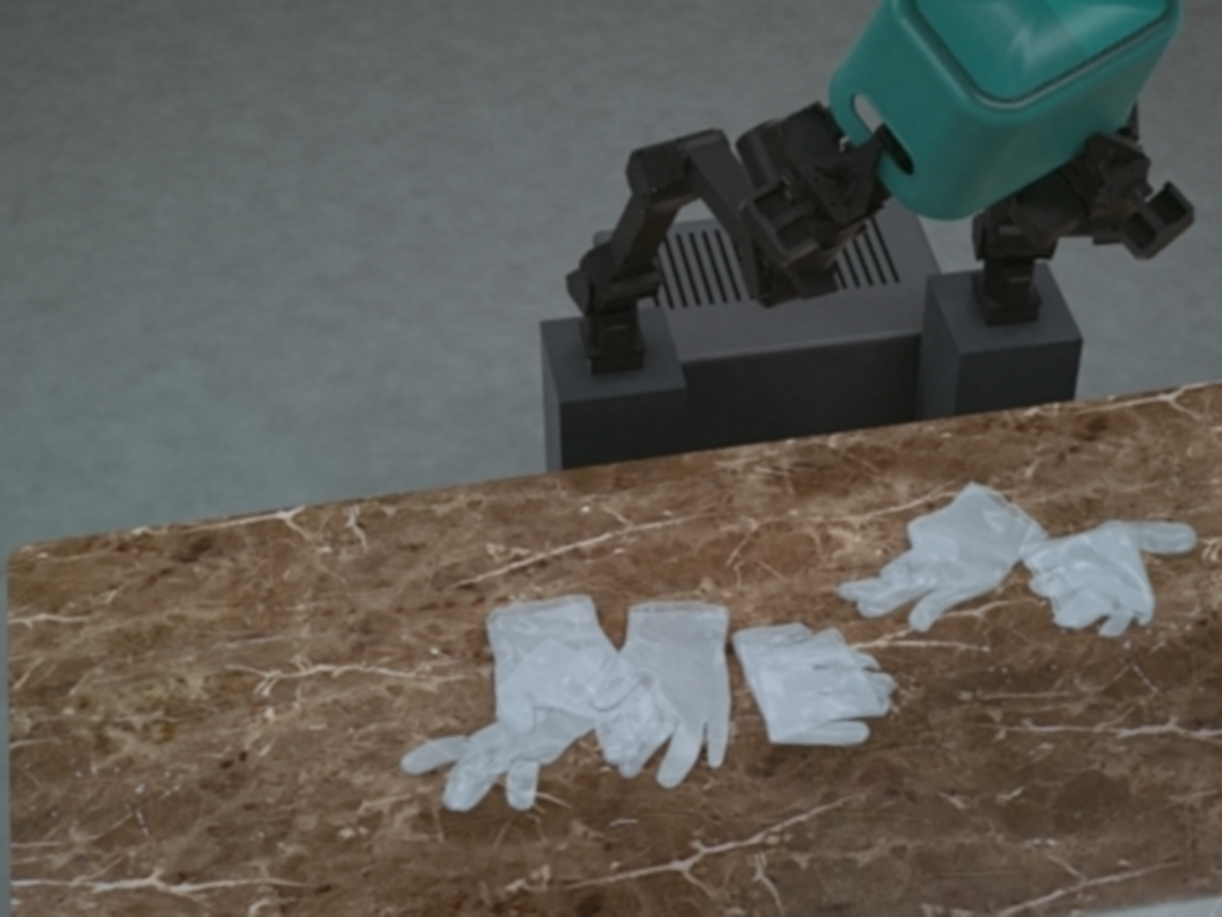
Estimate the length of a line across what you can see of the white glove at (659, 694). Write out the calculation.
Real size ≈ 13.0 cm
Endpoints: (593, 694), (729, 694)
Apparent size = 729 − 593 = 136 px
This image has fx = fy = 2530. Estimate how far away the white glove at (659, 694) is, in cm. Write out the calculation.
Depth = focal length × real size / apparent size = 2530 × 13.0 / 136 = 241.8 cm
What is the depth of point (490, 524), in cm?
257.2
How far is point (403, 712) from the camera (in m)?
2.386
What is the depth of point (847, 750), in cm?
234.4
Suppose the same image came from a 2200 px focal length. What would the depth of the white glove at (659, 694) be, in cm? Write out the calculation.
Depth = focal length × real size / apparent size = 2200 × 13.0 / 136 = 210.3 cm
